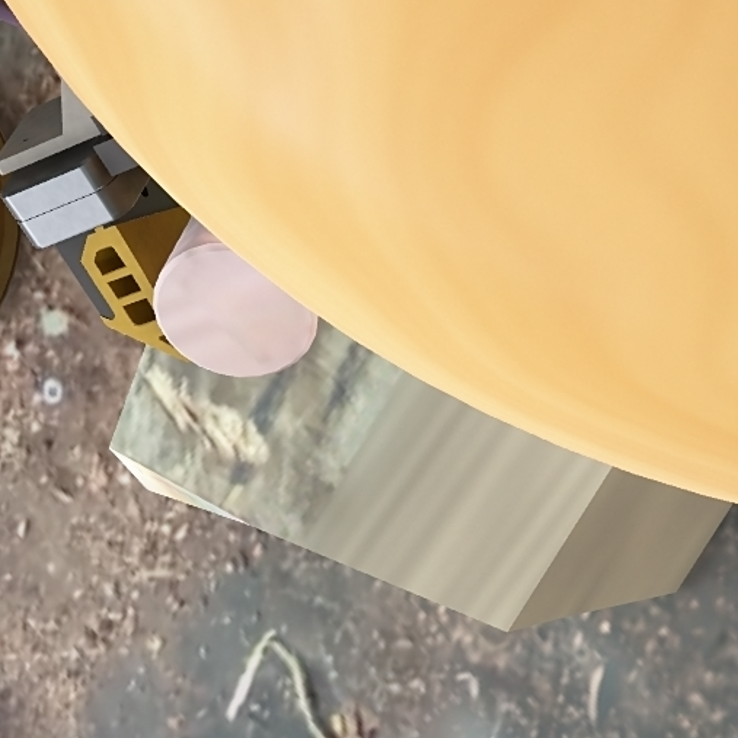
Between point x=386, y=127 and point x=580, y=575, the nearer to the camera turns out to be point x=386, y=127.
Between point x=350, y=417 and point x=482, y=83, the nearer to the camera turns out to be point x=482, y=83.
Point x=252, y=335 appears at a camera distance of 916 mm.
The direct distance between point x=252, y=335 and point x=470, y=606 works out to 143 mm.
